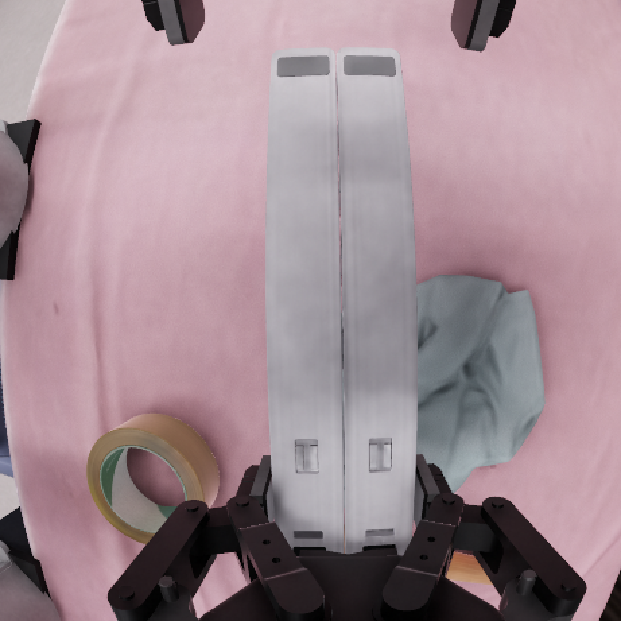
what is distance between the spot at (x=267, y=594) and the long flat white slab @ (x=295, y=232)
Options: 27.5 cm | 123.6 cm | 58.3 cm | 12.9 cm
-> 12.9 cm
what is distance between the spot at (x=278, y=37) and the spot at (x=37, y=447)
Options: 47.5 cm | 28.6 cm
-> 47.5 cm
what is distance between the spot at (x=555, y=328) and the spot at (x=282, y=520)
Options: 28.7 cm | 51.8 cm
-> 28.7 cm
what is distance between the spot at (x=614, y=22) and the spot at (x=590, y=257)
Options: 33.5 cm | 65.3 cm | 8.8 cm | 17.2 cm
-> 33.5 cm
